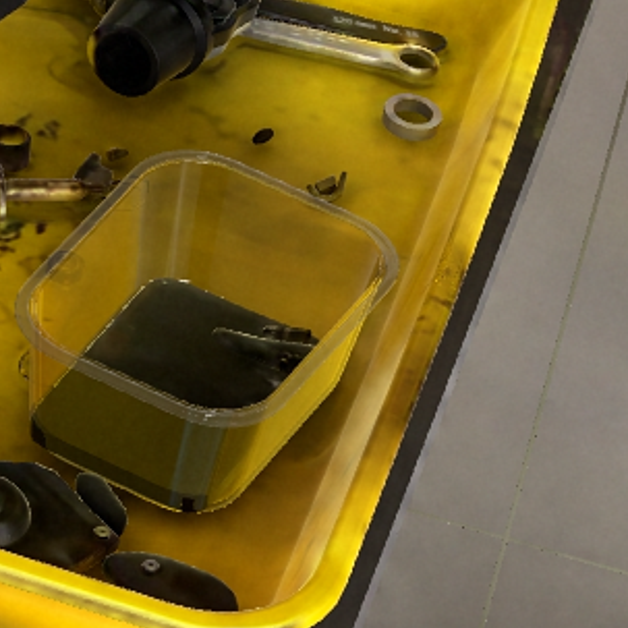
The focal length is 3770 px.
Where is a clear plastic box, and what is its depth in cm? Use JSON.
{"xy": [117, 363], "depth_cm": 107.5}
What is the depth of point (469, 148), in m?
1.15
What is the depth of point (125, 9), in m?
1.18
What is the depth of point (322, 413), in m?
1.09
